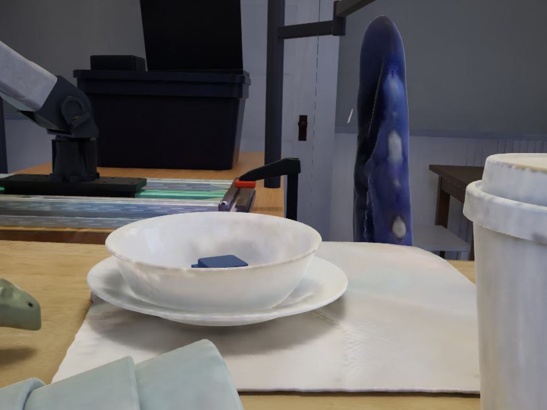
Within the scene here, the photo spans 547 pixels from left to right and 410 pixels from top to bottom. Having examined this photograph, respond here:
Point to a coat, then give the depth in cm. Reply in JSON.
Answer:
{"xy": [374, 207], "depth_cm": 70.2}

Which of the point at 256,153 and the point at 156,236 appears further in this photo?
the point at 256,153

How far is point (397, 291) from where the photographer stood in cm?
41.0

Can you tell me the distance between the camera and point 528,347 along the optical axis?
177 mm

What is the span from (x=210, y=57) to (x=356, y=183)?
0.758 meters

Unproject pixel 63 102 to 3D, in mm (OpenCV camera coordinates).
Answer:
(-286, -139, 771)

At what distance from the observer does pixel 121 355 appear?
29.8 centimetres

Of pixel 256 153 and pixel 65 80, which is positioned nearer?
pixel 65 80

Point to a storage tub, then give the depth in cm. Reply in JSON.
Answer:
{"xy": [193, 130], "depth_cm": 138.5}

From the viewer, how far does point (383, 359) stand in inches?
11.86

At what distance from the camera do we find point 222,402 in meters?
0.090

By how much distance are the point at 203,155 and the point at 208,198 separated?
1.952 feet

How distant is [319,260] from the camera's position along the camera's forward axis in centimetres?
42.4

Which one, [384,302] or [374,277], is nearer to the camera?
[384,302]

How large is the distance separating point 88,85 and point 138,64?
13.6 centimetres

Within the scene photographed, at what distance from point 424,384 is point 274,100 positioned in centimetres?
90.8

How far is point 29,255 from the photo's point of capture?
19.08 inches

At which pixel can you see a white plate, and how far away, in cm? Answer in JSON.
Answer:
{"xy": [322, 290], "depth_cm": 35.9}

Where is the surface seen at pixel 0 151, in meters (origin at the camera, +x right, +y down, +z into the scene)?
(-0.559, -0.110, 1.161)

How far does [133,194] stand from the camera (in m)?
0.834
